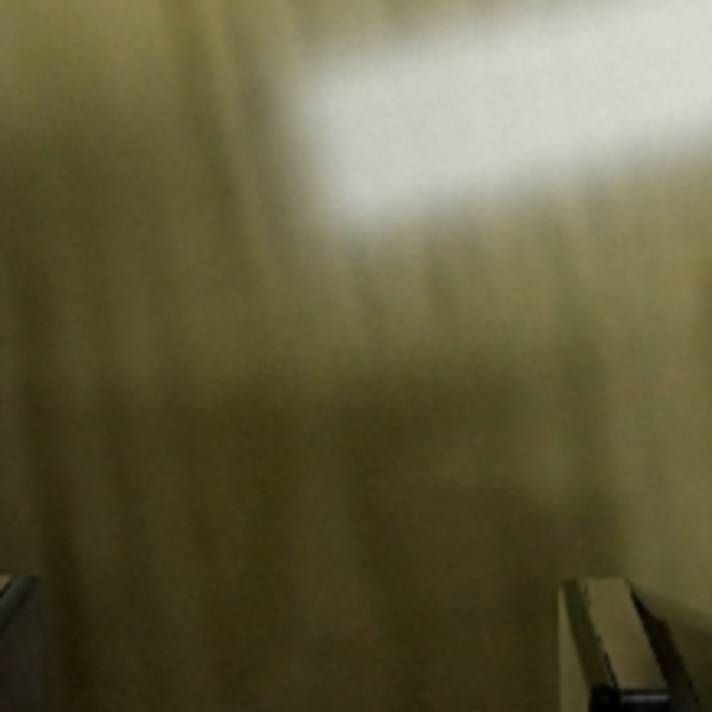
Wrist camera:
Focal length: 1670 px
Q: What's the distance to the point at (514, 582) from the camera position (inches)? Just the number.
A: 5.8
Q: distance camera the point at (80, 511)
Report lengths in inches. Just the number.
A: 5.8
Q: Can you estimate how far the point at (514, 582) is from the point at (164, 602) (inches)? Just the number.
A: 1.2
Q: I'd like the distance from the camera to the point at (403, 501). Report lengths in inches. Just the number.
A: 5.7
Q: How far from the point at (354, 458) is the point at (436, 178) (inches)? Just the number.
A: 1.0
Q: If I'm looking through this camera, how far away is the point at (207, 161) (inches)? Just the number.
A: 5.6
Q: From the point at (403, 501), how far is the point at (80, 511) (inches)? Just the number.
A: 1.1
